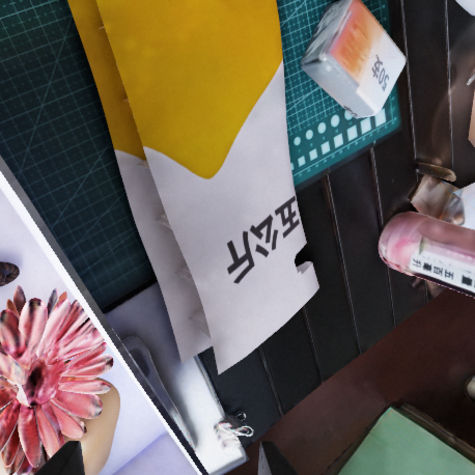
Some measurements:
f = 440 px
Operator: I want to know the distance between the gripper fingertips and the white orange box at (341, 48).
Robot: My estimate: 311 millimeters.
Operator: can u tell if the gerbera flower at (36, 424) is left or right of gripper
Robot: Left, I think.
Operator: Whether the pink bottle at (423, 245) is to the gripper's right.
Robot: Yes
Operator: Measure the gap from the fingertips to point (40, 326).
Robot: About 148 millimeters.
Operator: Could you work out how far sideways the hand must move to line up with point (210, 85)?
Robot: Looks like 16 millimeters to the right.
Operator: How far forward, along the gripper's axis, is the gerbera flower at (36, 424) from the tips of the jaws?
Robot: I'd say 102 millimeters.
